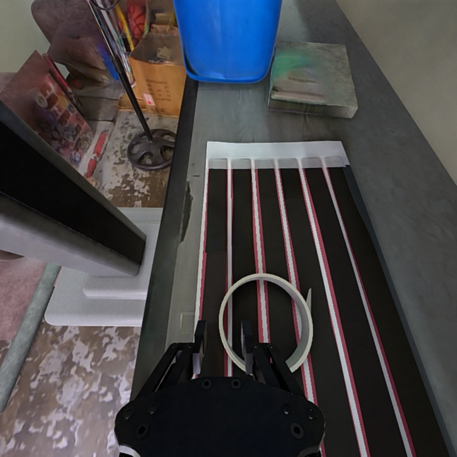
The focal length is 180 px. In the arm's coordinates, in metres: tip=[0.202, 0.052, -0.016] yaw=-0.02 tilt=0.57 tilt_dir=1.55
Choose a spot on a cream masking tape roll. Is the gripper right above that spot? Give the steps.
Cream masking tape roll: pixel (308, 335)
Going straight down, the gripper lands at: (225, 327)
Gap right in the picture: about 0.074 m
Gap up in the picture: about -0.006 m
Picture right, in the arm's axes = (cos(yaw), sin(yaw)) = (cos(-0.02), sin(-0.02)) = (1.000, -0.020)
Picture up, in the arm's axes = (-sin(yaw), cos(yaw)) = (0.020, 1.000)
Move = gap right * picture right + gap up * picture up = 0.074 * (1.000, -0.020) + (-0.006) * (0.020, 1.000) = (0.074, -0.007) m
New position = tip + move = (0.202, 0.052) + (0.074, -0.007) = (0.276, 0.045) m
Distance to move = sqrt(0.074^2 + (-0.007)^2) = 0.074 m
Lined up (within 0.02 m)? 0.074 >= 0.02, so no
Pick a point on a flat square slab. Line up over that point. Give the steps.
Flat square slab: pixel (318, 88)
Going straight down, the gripper lands at: (225, 327)
Gap right in the picture: about 0.168 m
Gap up in the picture: about 0.378 m
Picture right, in the arm's axes = (cos(yaw), sin(yaw)) = (cos(-0.02), sin(-0.02)) = (1.000, -0.020)
Picture up, in the arm's axes = (-sin(yaw), cos(yaw)) = (0.020, 1.000)
Move = gap right * picture right + gap up * picture up = 0.168 * (1.000, -0.020) + 0.378 * (0.020, 1.000) = (0.176, 0.375) m
New position = tip + move = (0.202, 0.052) + (0.176, 0.375) = (0.378, 0.427) m
Distance to move = sqrt(0.176^2 + 0.375^2) = 0.414 m
Already lined up (within 0.02 m)? 0.414 >= 0.02, so no
